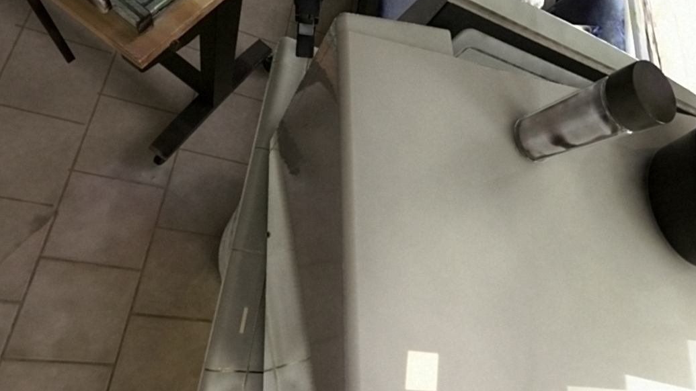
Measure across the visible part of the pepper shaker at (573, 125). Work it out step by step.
Actual size ≈ 7.0 cm
Edges: (519, 151), (610, 109)
Apparent size = √((610 − 519)² + (151 − 109)²) = 100 px
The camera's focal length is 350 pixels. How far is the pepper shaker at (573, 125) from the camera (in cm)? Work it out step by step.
Distance = focal length × actual size / apparent size = 350 × 7.0 / 100 = 24.5 cm
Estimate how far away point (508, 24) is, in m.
0.335
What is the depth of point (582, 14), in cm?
127.4
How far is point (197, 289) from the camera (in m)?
1.283
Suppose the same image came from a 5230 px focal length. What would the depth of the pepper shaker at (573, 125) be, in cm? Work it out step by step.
Distance = focal length × actual size / apparent size = 5230 × 7.0 / 100 = 366.1 cm
